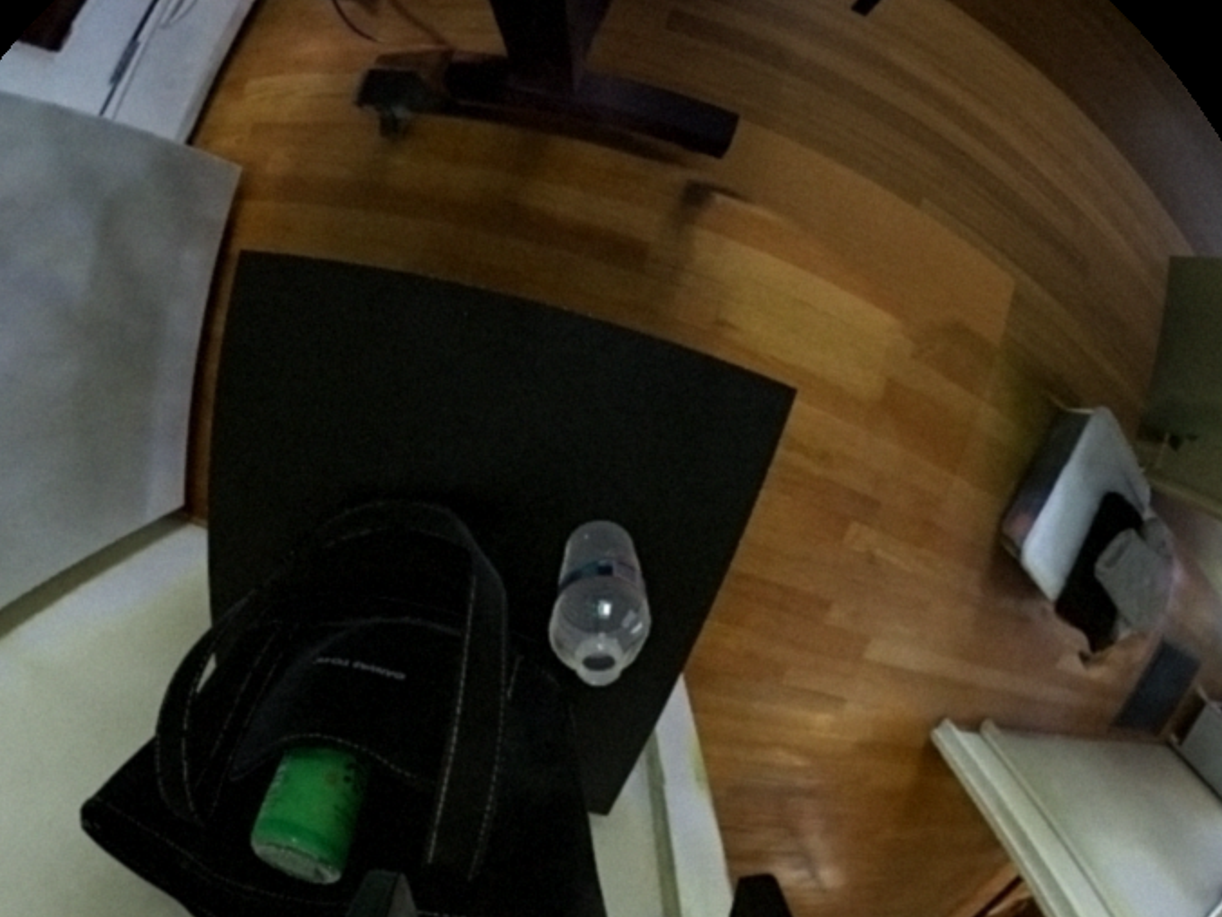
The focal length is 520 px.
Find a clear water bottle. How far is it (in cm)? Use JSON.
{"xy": [611, 639], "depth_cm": 30.1}
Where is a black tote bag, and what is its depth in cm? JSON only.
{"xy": [176, 805], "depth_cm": 25.1}
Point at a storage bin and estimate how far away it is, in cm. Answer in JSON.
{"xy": [1060, 444], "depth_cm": 79.7}
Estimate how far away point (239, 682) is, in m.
0.406
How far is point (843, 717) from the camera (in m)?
1.089
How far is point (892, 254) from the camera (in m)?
0.741
